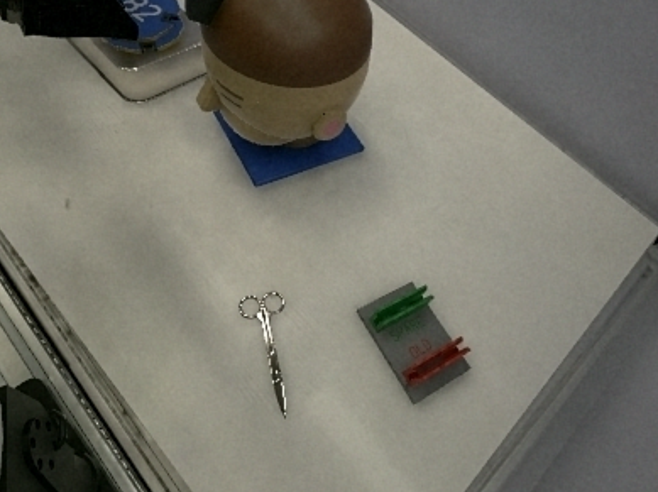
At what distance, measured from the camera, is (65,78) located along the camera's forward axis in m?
0.575

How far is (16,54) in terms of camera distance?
0.583m

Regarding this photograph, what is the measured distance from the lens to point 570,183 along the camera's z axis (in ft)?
2.019

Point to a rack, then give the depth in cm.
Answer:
[413,332], 44.6 cm

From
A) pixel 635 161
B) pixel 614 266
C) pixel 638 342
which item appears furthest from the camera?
pixel 635 161

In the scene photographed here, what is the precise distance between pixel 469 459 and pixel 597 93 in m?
0.542

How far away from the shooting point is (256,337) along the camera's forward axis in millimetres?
428

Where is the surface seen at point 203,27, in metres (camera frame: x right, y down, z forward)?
(-0.125, -0.215, 0.419)

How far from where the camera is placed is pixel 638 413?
0.372 meters

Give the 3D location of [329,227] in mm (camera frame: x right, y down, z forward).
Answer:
(1, -20, 513)

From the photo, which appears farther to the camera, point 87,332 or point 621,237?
point 621,237

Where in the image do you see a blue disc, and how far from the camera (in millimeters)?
(169, 41), 567 millimeters

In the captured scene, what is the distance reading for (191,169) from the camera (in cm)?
52.8

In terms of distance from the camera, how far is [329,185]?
0.547m

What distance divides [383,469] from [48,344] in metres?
0.374

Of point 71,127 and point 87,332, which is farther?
point 71,127

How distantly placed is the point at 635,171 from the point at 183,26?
0.694 meters

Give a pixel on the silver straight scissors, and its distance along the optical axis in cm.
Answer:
(281, 394), 39.7 cm

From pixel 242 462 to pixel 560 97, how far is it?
0.678 meters

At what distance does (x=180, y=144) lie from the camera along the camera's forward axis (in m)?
0.546
